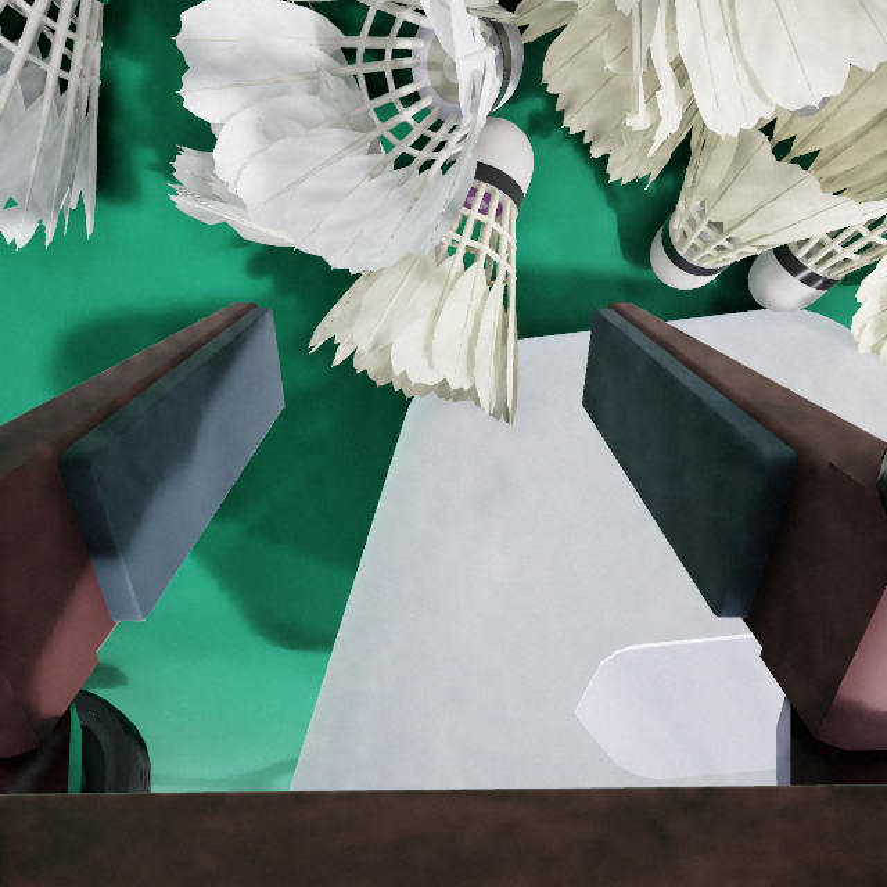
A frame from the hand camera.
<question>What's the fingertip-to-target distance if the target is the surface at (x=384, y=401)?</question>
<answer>14.7 centimeters.</answer>
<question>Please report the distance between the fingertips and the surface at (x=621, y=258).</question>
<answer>13.1 centimeters.</answer>
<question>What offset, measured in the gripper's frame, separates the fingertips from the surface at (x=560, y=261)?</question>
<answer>4.8 centimeters to the right, 0.2 centimeters up, 10.9 centimeters forward.</answer>
